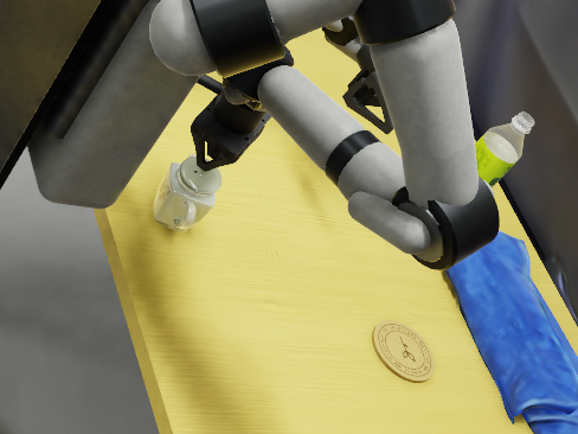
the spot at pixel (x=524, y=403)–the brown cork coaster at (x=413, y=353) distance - 0.16 metres
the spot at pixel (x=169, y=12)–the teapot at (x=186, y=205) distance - 0.52 metres
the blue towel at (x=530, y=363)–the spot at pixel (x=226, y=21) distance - 0.88 metres
